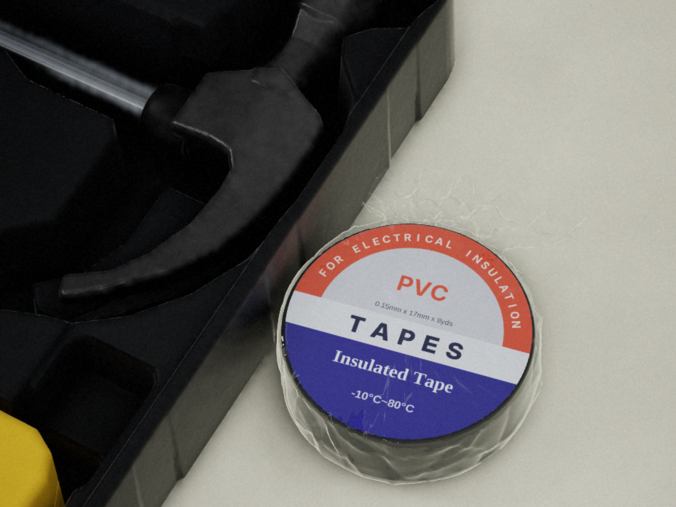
lens-to-point at x=86, y=449 distance (cm): 48.8
the point at x=38, y=170 z distance from camera (cm): 50.6
depth at the point at x=215, y=403 (cm): 49.7
the point at x=218, y=334 to the point at x=86, y=449 straight line (cm): 3.5
d(the point at x=38, y=170, the point at x=269, y=350) (cm): 6.1
depth of the point at x=213, y=337 (cm): 48.2
